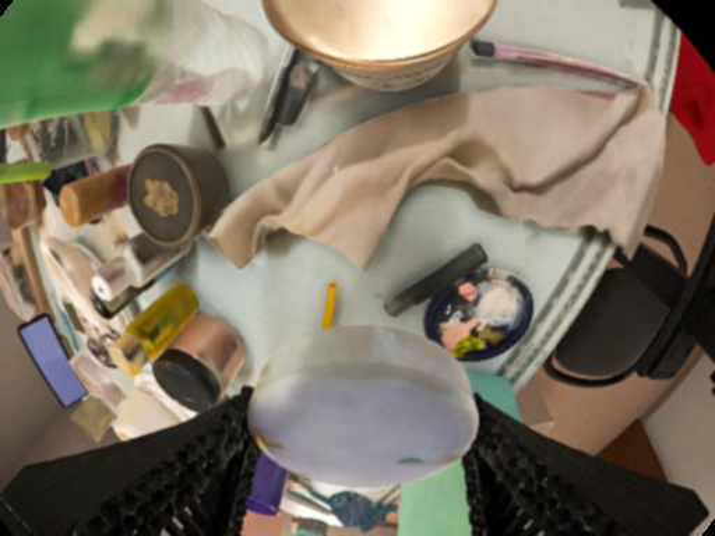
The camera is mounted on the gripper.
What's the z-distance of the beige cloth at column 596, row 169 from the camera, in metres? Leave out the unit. 0.148
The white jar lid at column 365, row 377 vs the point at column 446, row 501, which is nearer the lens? white jar lid at column 365, row 377
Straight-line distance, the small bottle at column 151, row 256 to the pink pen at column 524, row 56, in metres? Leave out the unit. 0.281
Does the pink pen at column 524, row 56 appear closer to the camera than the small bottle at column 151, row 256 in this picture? Yes
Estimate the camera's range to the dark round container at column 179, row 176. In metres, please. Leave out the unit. 0.159
